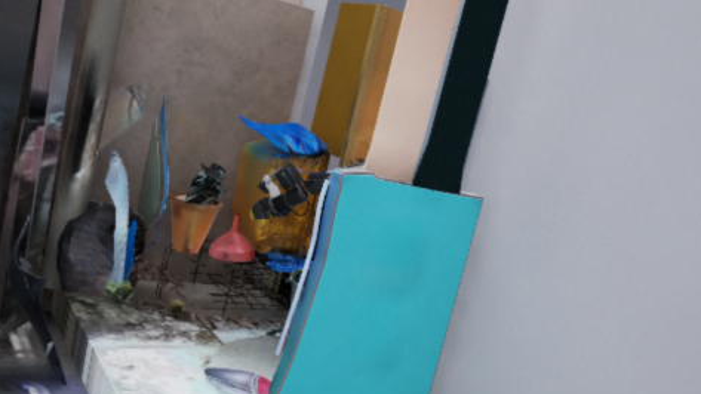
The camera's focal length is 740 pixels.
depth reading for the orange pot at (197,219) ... 2.43 m
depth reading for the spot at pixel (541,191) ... 1.67 m
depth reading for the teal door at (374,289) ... 1.63 m
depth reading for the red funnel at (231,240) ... 2.44 m
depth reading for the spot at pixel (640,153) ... 1.49 m
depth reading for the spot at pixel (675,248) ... 1.40 m
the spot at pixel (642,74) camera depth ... 1.50 m
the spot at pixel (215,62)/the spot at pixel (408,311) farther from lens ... the spot at pixel (215,62)
